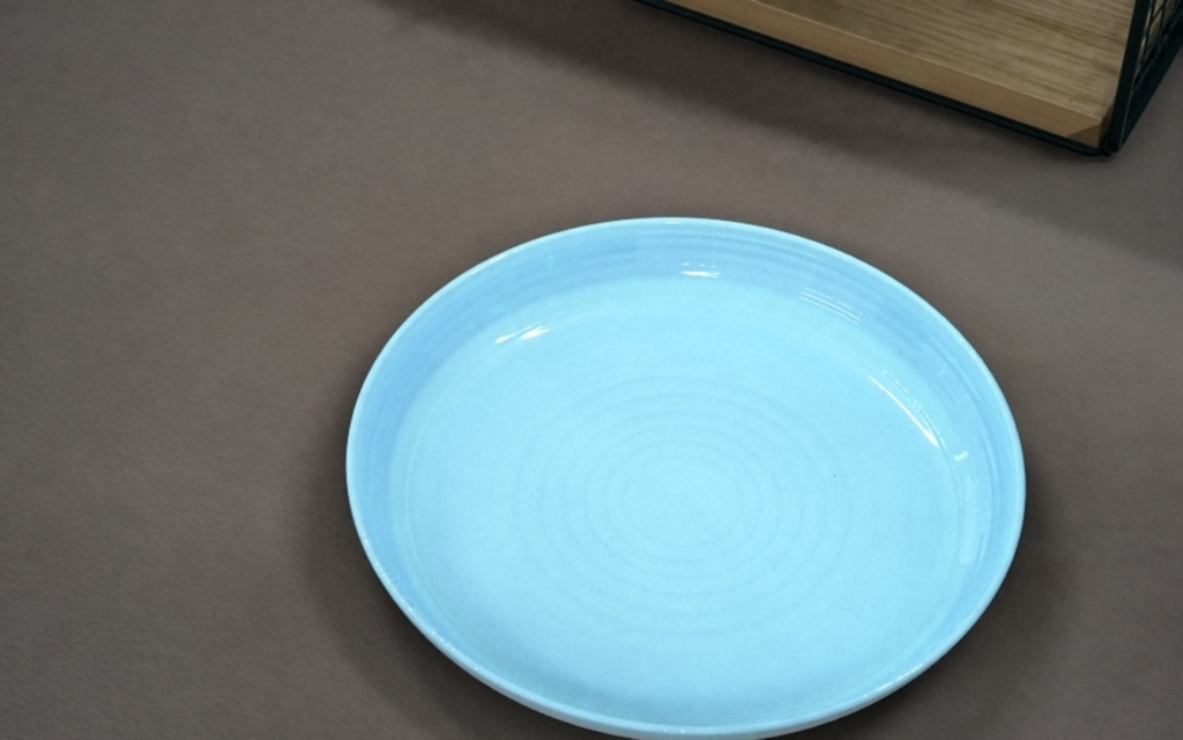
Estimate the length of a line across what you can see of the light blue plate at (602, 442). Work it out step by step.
Physical size ~ 18.7 cm
Edges: (346, 478), (1025, 478)
Size in the image = 1025 - 346 = 679 px
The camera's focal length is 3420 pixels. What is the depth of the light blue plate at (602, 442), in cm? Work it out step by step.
Depth = focal length * physical size / size in the image = 3420 * 18.7 / 679 = 94.2 cm
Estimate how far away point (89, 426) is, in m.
0.97
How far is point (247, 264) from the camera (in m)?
1.01
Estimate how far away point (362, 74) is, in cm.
106.9
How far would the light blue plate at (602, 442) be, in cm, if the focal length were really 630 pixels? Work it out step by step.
Depth = focal length * physical size / size in the image = 630 * 18.7 / 679 = 17.4 cm
